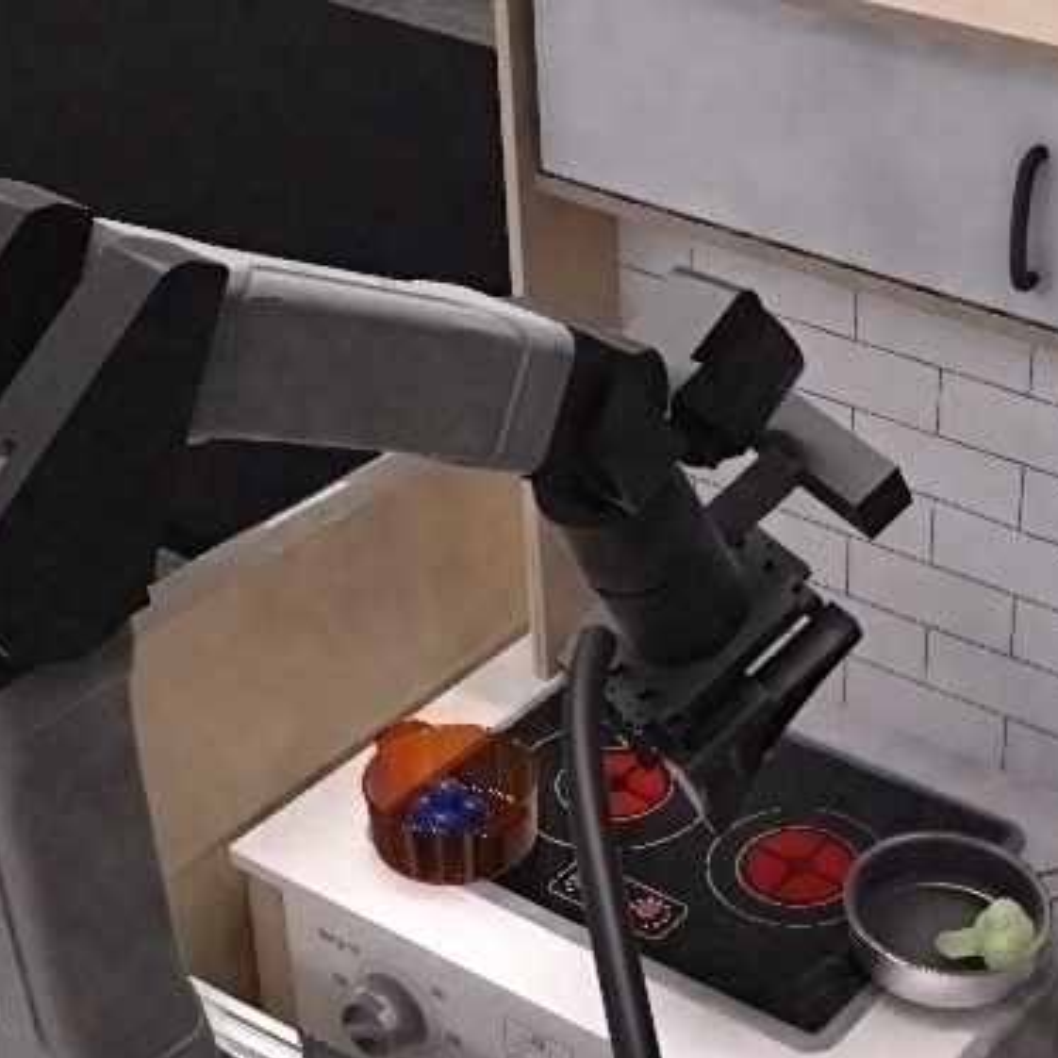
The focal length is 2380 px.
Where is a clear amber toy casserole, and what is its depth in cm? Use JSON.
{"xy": [513, 799], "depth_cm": 120.3}
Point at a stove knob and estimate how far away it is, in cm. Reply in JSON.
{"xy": [383, 1008], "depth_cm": 115.4}
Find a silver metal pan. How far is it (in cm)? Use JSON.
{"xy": [954, 875], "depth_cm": 115.5}
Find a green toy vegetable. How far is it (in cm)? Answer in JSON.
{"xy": [1011, 926], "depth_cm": 109.5}
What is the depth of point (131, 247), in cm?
67.3
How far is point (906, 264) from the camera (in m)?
1.040
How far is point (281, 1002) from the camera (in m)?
1.237
